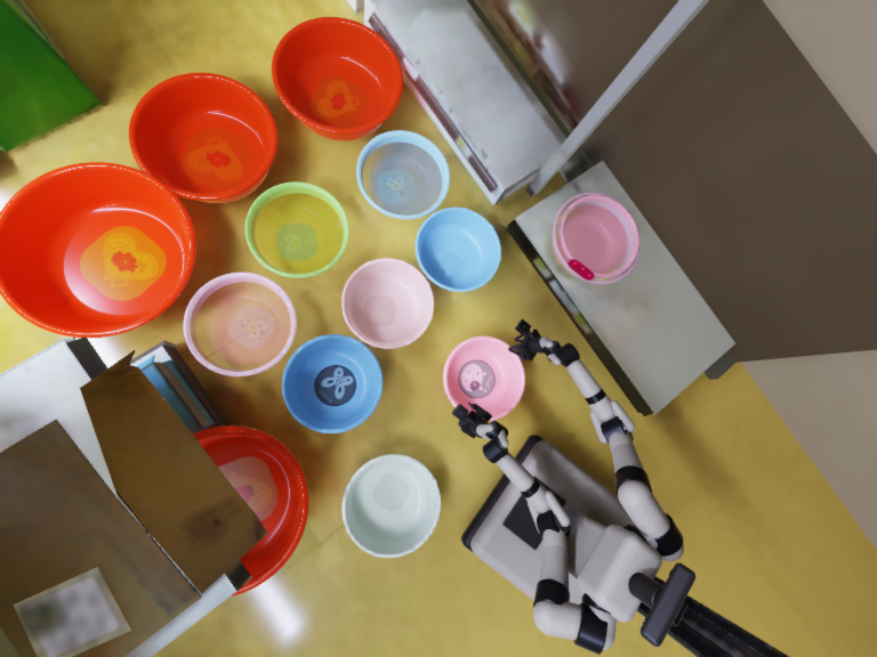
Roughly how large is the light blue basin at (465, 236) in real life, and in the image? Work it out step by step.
Real size ≈ 34.7 cm
Edges: (415, 249), (501, 249)
Size in the image = 501 - 415 = 86 px
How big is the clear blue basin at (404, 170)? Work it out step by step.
Real size ≈ 37.2 cm
Edges: (356, 174), (449, 174)
Size in the image = 449 - 356 = 93 px
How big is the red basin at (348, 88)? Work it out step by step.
Real size ≈ 50.5 cm
Edges: (291, 29), (383, 122)
Size in the image = sqrt((383 - 291)^2 + (122 - 29)^2) = 131 px
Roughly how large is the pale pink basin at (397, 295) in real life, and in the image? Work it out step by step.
Real size ≈ 34.5 cm
Edges: (355, 270), (420, 335)
Size in the image = sqrt((420 - 355)^2 + (335 - 270)^2) = 92 px
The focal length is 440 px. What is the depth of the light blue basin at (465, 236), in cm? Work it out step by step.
Depth = focal length * real size / size in the image = 440 * 34.7 / 86 = 177.5 cm
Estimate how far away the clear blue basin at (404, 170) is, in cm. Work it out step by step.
Depth = focal length * real size / size in the image = 440 * 37.2 / 93 = 176.0 cm
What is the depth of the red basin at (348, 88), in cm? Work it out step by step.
Depth = focal length * real size / size in the image = 440 * 50.5 / 131 = 169.6 cm
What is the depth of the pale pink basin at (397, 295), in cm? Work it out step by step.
Depth = focal length * real size / size in the image = 440 * 34.5 / 92 = 165.0 cm
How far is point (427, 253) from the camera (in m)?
1.824
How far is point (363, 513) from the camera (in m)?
1.623
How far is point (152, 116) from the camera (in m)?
1.599
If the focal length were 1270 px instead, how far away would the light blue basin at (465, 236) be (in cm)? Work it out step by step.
Depth = focal length * real size / size in the image = 1270 * 34.7 / 86 = 512.4 cm
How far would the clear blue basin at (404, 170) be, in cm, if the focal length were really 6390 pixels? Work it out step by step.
Depth = focal length * real size / size in the image = 6390 * 37.2 / 93 = 2556.0 cm
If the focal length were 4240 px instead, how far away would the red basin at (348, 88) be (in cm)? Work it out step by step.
Depth = focal length * real size / size in the image = 4240 * 50.5 / 131 = 1634.5 cm
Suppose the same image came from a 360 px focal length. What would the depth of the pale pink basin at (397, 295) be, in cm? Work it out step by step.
Depth = focal length * real size / size in the image = 360 * 34.5 / 92 = 135.0 cm
